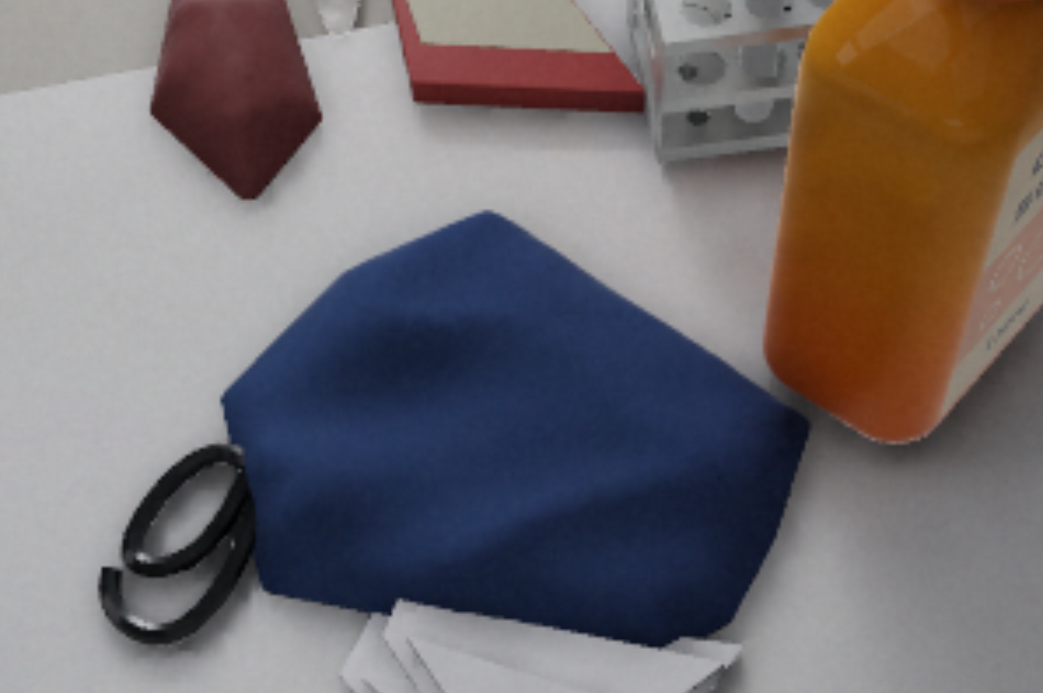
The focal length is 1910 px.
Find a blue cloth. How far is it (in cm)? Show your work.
Position in the image: (498, 397)
Edges: (228, 386), (800, 459)
Size in pixels = sqrt((800 - 228)**2 + (459 - 386)**2) = 577 px
True size ~ 23.1 cm
Depth = focal length * true size / size in pixels = 1910 * 23.1 / 577 = 76.5 cm
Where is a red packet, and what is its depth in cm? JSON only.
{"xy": [551, 50], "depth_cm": 86.8}
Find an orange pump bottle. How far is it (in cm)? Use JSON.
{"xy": [1013, 71], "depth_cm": 58.8}
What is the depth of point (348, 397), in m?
0.776
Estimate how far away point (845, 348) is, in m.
0.709
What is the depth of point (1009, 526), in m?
0.724
